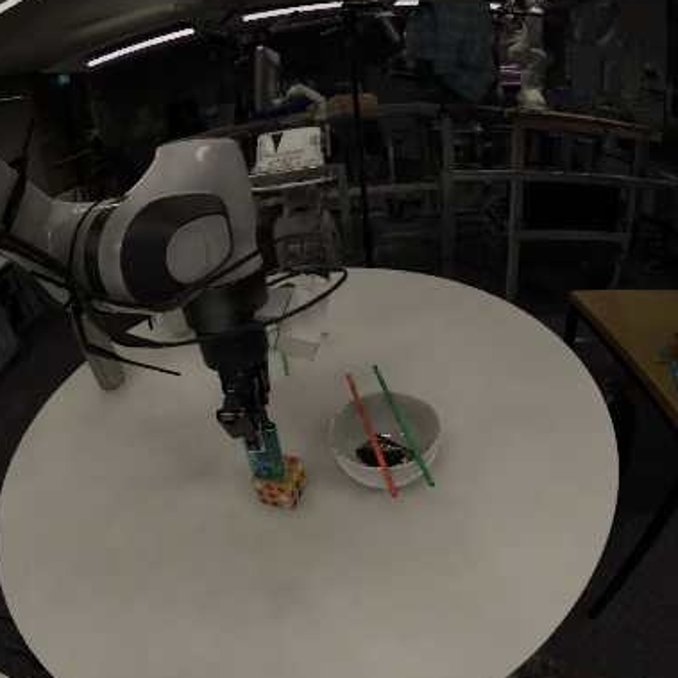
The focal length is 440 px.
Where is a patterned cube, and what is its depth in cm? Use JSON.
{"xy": [274, 492], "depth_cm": 58.5}
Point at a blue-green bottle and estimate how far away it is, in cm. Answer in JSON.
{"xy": [272, 473], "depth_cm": 55.8}
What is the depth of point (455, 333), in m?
0.925
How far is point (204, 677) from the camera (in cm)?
41.7
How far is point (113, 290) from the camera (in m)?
0.276
